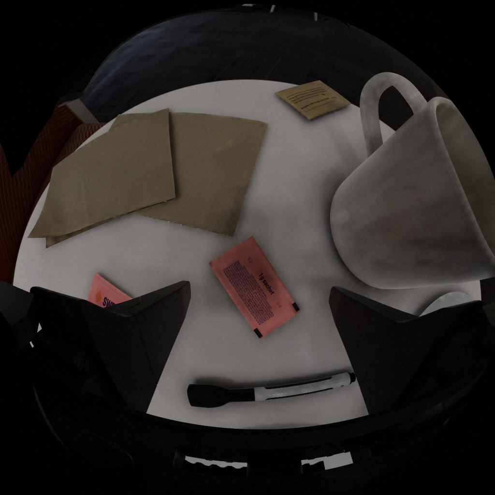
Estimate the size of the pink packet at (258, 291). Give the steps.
True size: about 6.3 cm
Edges: (230, 249), (280, 325)
Size in the image = sqrt((280 - 230)^2 + (325 - 249)^2) = 91 px
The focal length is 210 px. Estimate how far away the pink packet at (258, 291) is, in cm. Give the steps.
Depth = focal length * true size / size in the image = 210 * 6.3 / 91 = 14.5 cm
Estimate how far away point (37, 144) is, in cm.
38.1
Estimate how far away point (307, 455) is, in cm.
2.3
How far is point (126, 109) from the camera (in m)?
1.03
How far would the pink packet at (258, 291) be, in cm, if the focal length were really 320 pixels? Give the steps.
Depth = focal length * true size / size in the image = 320 * 6.3 / 91 = 22.2 cm
